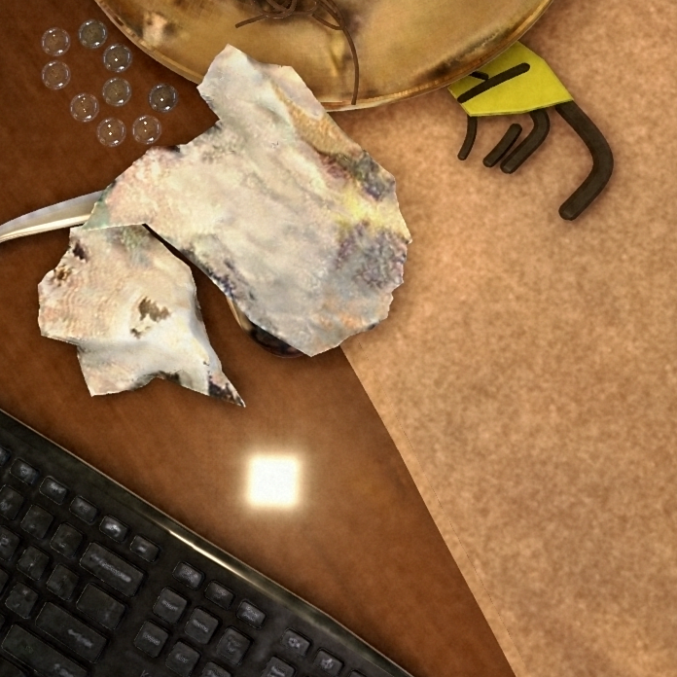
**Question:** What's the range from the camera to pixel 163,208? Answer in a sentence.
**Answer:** I'd estimate 73.2 centimeters.

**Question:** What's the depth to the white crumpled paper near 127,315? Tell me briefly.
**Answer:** Approximately 71.9 centimeters.

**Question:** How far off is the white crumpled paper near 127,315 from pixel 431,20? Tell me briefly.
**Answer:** Straight line: 22.0 centimeters.

